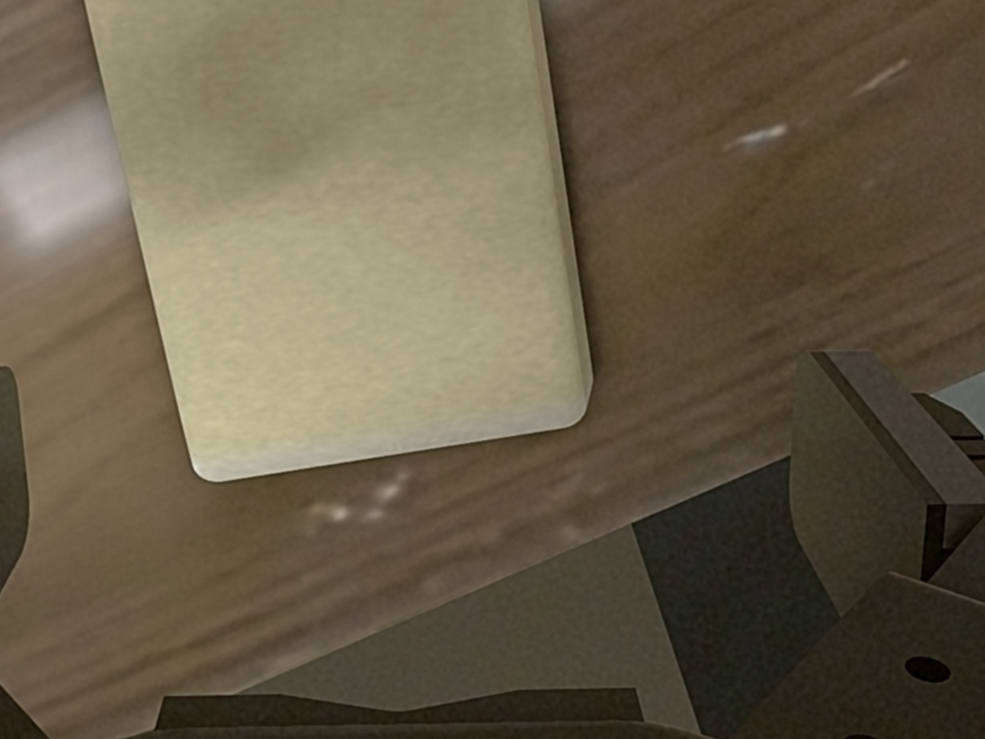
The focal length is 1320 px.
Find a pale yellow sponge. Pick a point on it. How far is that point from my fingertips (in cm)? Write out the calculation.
Where the fingertips would meet: pixel (407, 415), depth ≈ 15.2 cm
Pale yellow sponge: pixel (401, 126), depth ≈ 22.1 cm
Ahead = object depth - fingertip depth = 22.1 - 15.2 = 6.9 cm
Right of the fingertips ≈ -0.1 cm
Down from the fingertips ≈ -3.7 cm
Distance = √(ahead² + right² + down²) = √(6.9² + (-0.1)² + (-3.7)²) = 7.8 cm
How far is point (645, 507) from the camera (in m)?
0.259
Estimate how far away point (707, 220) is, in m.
0.244
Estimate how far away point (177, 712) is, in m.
0.085
